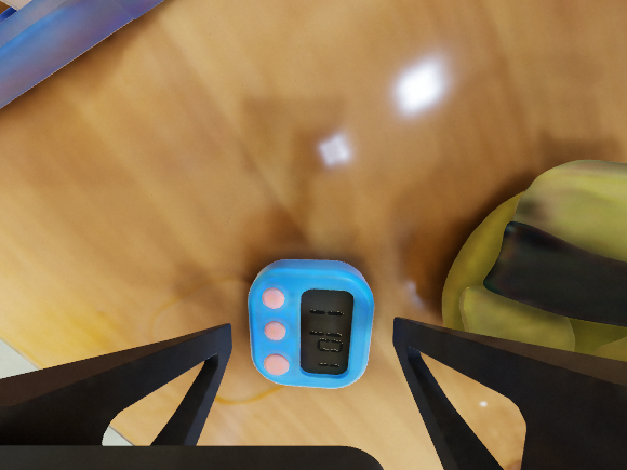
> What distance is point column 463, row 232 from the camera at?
0.105 m
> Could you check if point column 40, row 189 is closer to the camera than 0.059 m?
no
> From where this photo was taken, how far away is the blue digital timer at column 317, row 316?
0.101 m
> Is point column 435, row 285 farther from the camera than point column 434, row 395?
yes
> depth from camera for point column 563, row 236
0.070 m
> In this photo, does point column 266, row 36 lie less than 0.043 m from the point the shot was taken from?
no
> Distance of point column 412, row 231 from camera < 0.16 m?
yes
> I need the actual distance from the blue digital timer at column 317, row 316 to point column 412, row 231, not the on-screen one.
0.063 m
